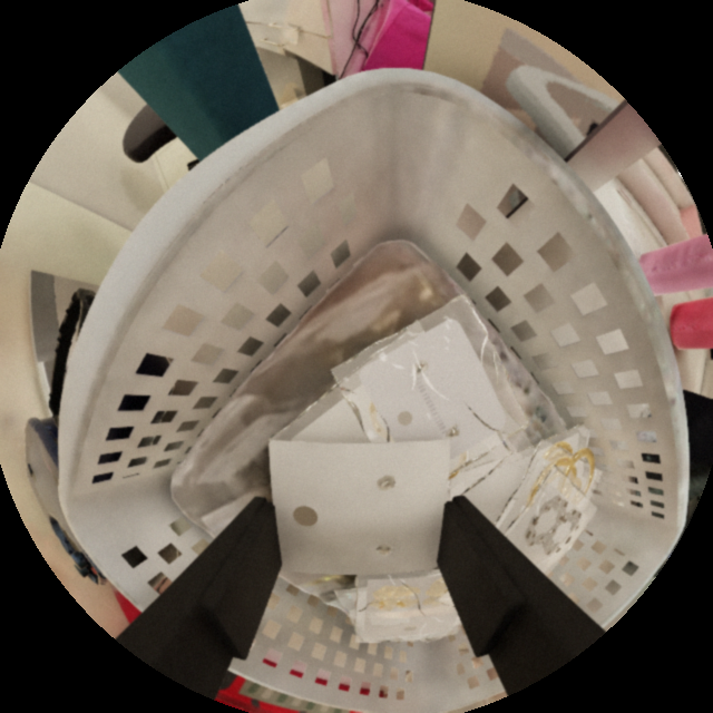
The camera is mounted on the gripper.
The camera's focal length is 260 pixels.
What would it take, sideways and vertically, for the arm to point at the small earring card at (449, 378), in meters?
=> Right by 0.026 m, up by 0.046 m
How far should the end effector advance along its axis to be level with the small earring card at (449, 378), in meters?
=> 0.007 m
